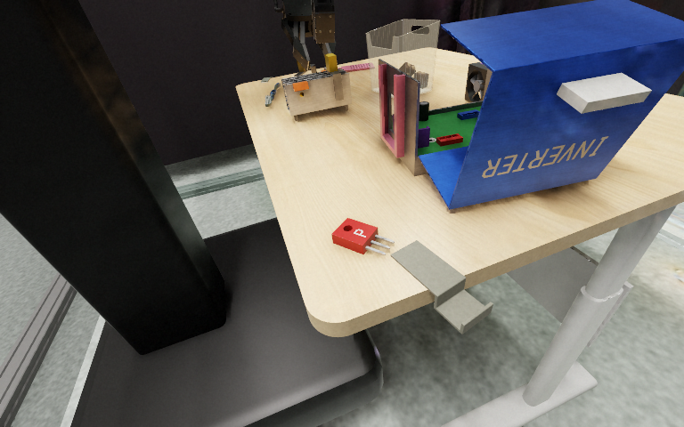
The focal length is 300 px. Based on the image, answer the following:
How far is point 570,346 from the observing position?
1.621 ft

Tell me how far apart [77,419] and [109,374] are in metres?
0.08

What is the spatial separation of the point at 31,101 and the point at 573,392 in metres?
1.03

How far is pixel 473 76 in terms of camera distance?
1.647 ft

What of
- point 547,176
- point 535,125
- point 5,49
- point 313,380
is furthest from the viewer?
point 313,380

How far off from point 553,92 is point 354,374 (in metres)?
0.52

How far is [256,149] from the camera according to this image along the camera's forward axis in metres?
0.46

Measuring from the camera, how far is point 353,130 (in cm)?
47.6

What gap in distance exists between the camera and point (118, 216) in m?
0.46

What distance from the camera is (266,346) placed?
0.60 meters

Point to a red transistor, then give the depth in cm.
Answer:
[356, 239], 25.5 cm

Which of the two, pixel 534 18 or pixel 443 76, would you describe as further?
pixel 443 76

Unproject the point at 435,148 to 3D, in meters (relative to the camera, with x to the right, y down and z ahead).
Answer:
(0.110, -0.077, 0.359)

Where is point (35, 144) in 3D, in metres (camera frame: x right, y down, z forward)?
(-0.377, -0.085, 0.374)

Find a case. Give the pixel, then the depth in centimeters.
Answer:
(606, 84), 19.6 centimeters

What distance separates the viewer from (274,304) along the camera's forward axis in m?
0.68

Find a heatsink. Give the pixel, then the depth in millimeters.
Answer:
(318, 93), 513 millimeters

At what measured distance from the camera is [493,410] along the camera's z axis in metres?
0.64

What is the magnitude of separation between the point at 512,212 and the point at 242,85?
75.1cm

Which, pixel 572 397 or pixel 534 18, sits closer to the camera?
pixel 534 18

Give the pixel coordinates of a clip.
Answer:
(329, 68)
